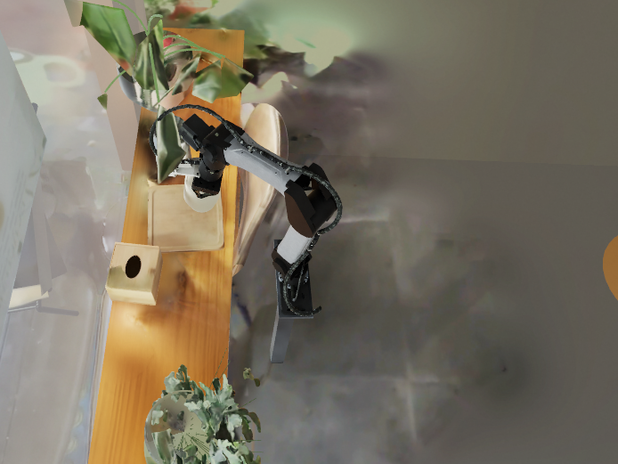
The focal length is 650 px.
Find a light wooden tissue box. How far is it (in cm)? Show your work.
Location: (135, 283)
Endpoints: (130, 302), (137, 244)
Size in the image = sqrt((137 - 130)^2 + (302 - 244)^2) = 58 px
True size: about 14.6 cm
Distance = focal length * true size / size in the image = 650 * 14.6 / 58 = 163.6 cm
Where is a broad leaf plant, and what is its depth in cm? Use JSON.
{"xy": [140, 57], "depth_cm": 157.8}
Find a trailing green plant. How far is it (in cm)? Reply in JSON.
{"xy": [179, 447], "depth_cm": 128.9}
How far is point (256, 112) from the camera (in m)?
1.863
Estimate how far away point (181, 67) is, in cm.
182.8
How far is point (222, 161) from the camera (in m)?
1.407
